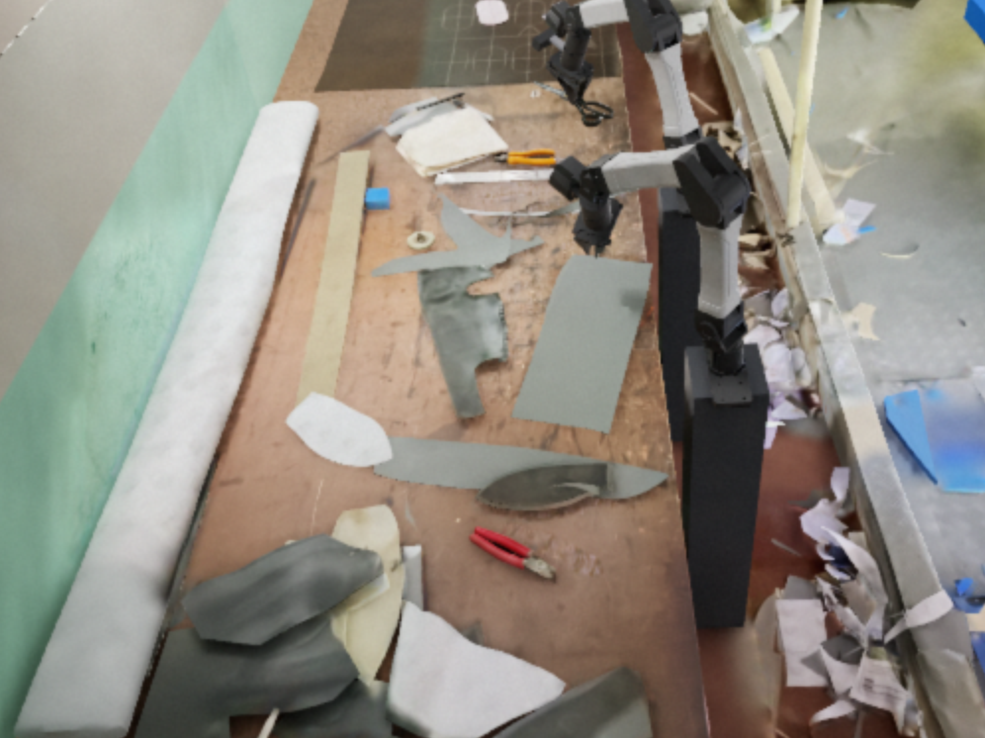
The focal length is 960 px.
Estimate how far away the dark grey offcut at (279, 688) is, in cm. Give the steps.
Real span ≈ 31.1 cm
Endpoints: (142, 711), (355, 677)
Span in pixels = √((355 − 142)² + (711 − 677)²) = 216 px
Depth = focal length × real span / span in pixels = 960 × 31.1 / 216 = 138.2 cm
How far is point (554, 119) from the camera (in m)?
2.568
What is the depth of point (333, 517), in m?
1.656
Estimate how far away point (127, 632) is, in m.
1.451
